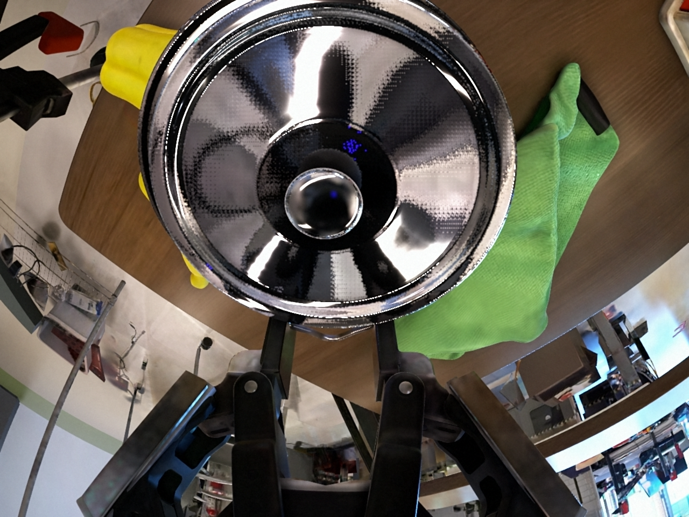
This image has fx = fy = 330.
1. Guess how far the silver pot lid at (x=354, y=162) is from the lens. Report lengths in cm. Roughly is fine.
About 7 centimetres.
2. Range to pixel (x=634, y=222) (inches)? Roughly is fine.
It's roughly 8 inches from the lens.
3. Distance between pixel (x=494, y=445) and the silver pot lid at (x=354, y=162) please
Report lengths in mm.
Close to 82 millimetres.
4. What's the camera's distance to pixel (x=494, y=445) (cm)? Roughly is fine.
Around 7 centimetres.
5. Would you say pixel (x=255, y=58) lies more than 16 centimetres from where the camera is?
no
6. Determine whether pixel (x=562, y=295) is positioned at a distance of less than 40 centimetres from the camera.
yes
